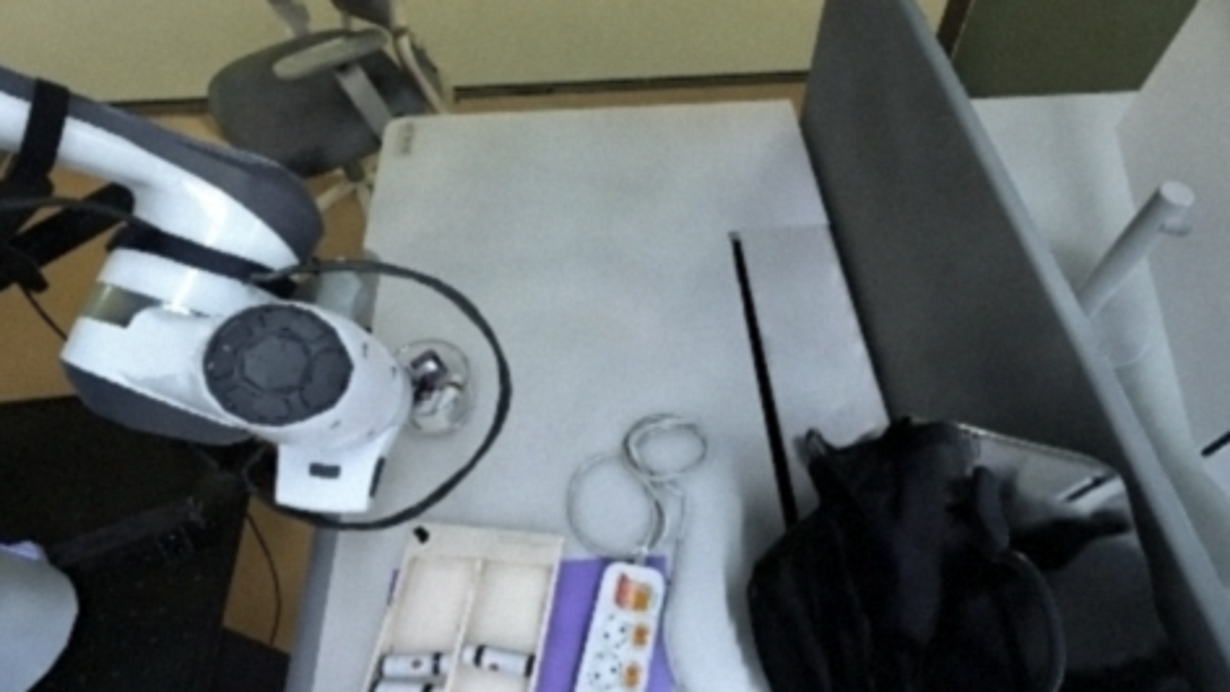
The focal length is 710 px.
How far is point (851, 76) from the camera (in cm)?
108.3
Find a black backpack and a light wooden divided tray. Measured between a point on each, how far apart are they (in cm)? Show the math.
Black backpack: pixel (994, 599), depth ~ 51.9 cm
Light wooden divided tray: pixel (508, 581), depth ~ 85.5 cm
Offset in the image plane ~ 45.7 cm
Depth offset = 85.5 - 51.9 = 33.6 cm
Total distance = sqrt(offset in the image plane**2 + depth offset**2) = sqrt(45.7**2 + 33.6**2) = 56.7 cm
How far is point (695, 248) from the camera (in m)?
1.172
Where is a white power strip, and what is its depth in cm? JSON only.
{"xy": [615, 641], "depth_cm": 80.3}
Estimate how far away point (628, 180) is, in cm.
125.5
